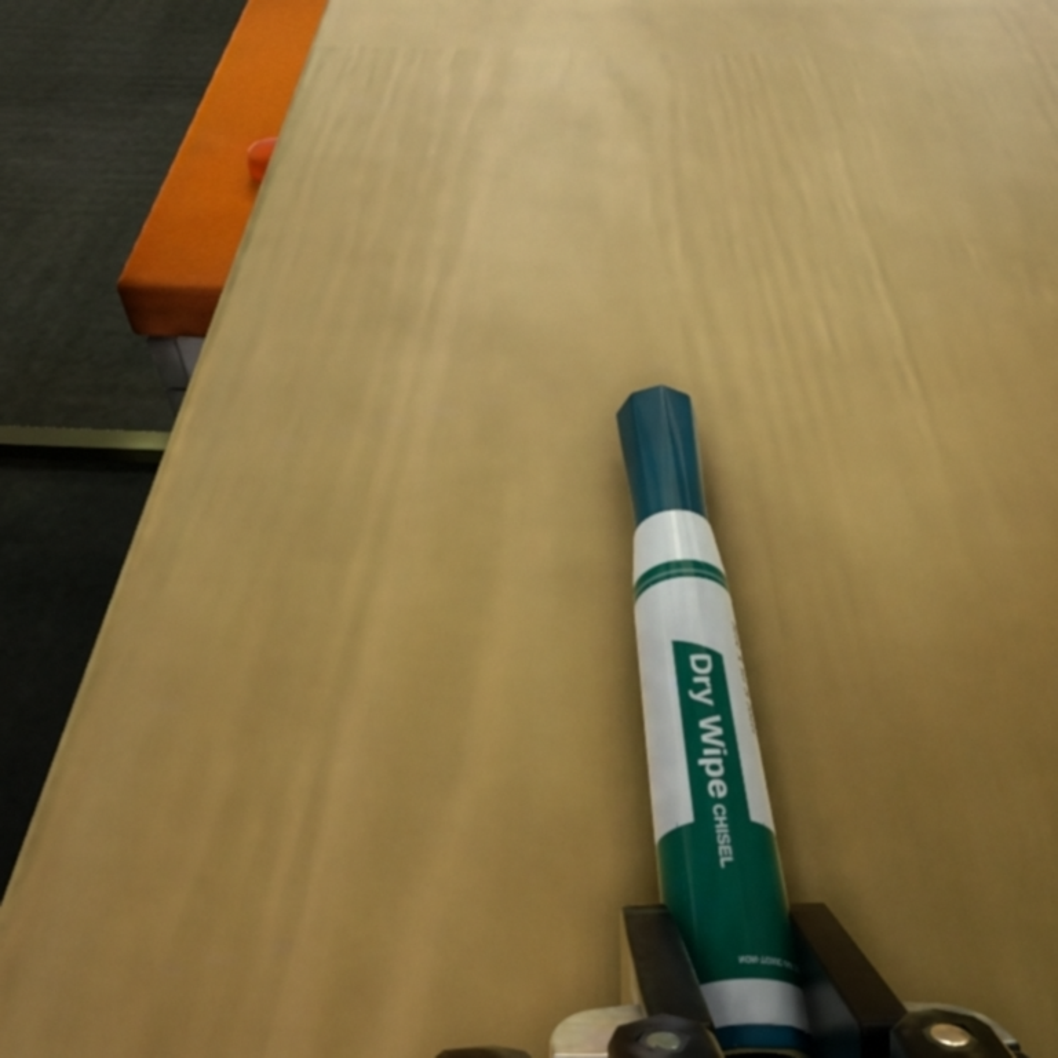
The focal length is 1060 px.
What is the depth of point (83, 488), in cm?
125.6
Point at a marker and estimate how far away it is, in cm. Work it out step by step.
Position in the image: (743, 890)
Opposite edges: (651, 801), (764, 779)
Apparent size = √((764 - 651)² + (801 - 779)²) = 115 px
Actual size ≈ 1.8 cm
Distance from the camera = focal length × actual size / apparent size = 1060 × 1.8 / 115 = 16.6 cm
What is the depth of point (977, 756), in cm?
19.1
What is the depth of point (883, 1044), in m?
0.123
